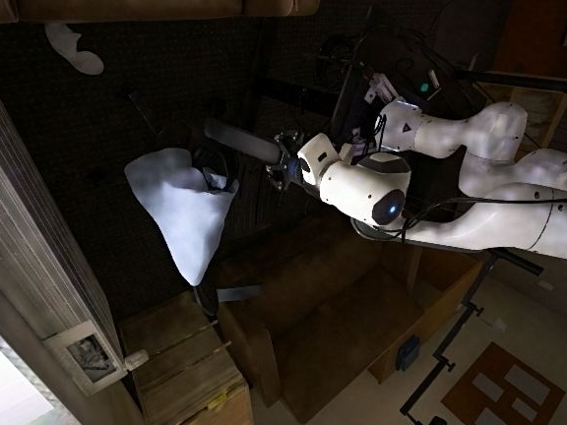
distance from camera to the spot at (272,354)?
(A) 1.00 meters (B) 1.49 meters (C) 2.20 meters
(B)
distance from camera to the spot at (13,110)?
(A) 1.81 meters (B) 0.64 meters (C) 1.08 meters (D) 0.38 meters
(C)
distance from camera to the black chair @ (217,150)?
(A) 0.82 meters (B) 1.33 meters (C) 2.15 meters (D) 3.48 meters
(A)
